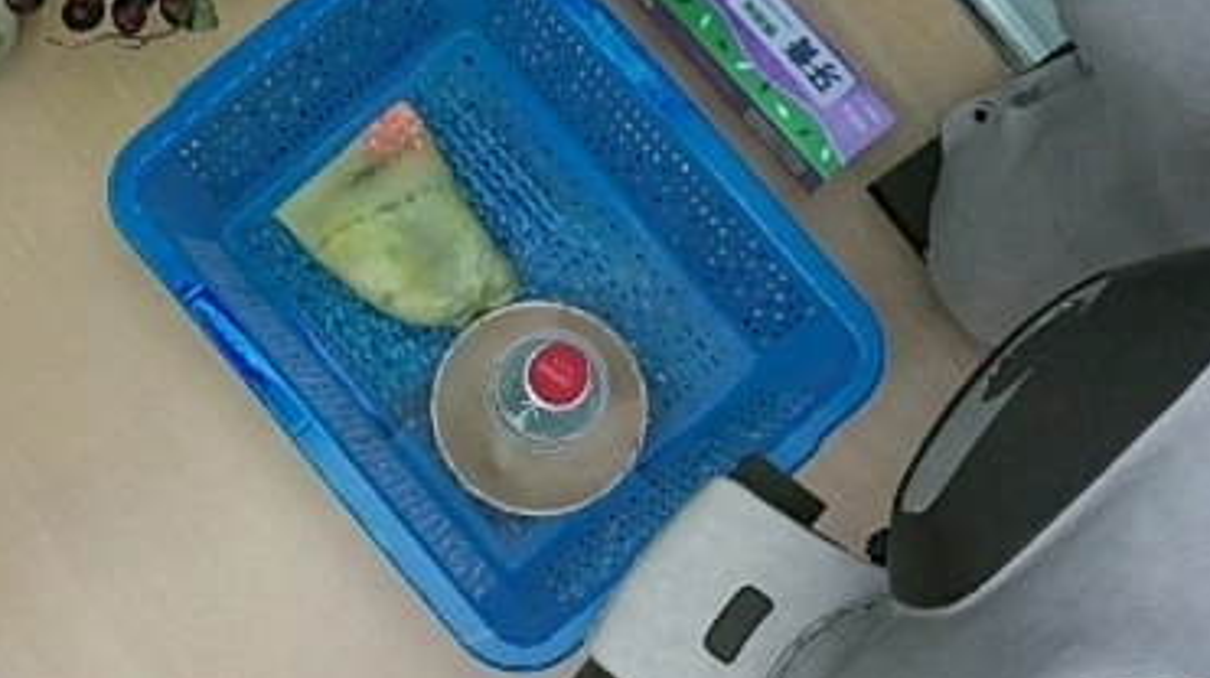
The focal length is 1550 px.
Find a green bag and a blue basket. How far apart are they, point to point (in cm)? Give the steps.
Green bag: at (438, 262), depth: about 88.9 cm
Blue basket: at (833, 373), depth: about 81.1 cm
Difference in the image plane: about 21.4 cm
Depth difference = 88.9 - 81.1 = 7.8 cm
Total distance = sqrt(difference in the image plane^2 + depth difference^2) = sqrt(21.4^2 + 7.8^2) = 22.8 cm
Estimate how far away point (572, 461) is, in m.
0.881
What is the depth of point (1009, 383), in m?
0.348
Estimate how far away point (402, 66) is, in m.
0.920
